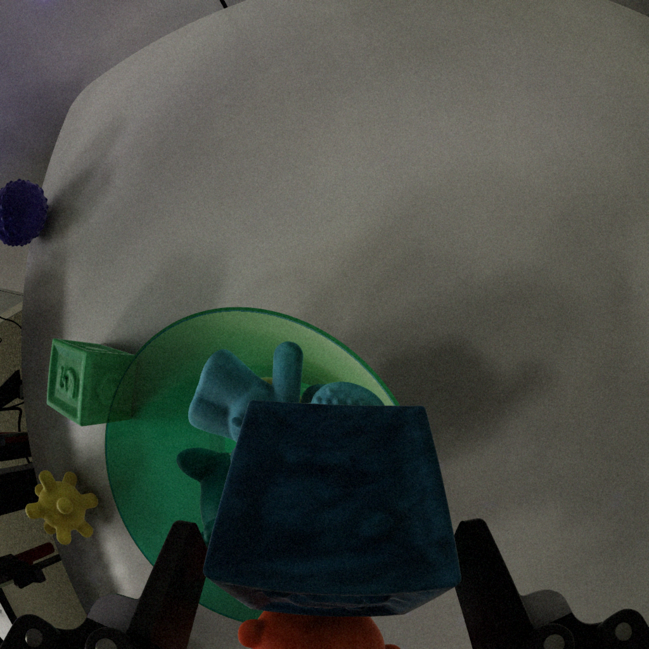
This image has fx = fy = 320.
**Question:** In this picture, how far from the camera is the purple ball at pixel (x=14, y=198)? Round it. Write numbers in words.
**Answer:** twenty-two centimetres

**Question:** How far from the camera would you say the dark blue cube at pixel (x=327, y=533) is? Round it. Write numbers in words.
**Answer:** six centimetres

**Question:** Please tell me the depth of the yellow toy at pixel (x=64, y=498) as seen from the camera. Round it. Write numbers in words.
**Answer:** eighteen centimetres

**Question:** So how far away from us is the light blue toy at pixel (x=218, y=381) in this picture? Round it. Write numbers in words.
**Answer:** fourteen centimetres

**Question:** Find the depth of the spot at (x=330, y=321). Round it. Write numbers in words.
**Answer:** twenty centimetres

**Question:** What's the spatial distance between the yellow toy at pixel (x=64, y=498) and the light blue toy at pixel (x=218, y=381)? Round it. Write numbers in words.
**Answer:** twenty-two centimetres

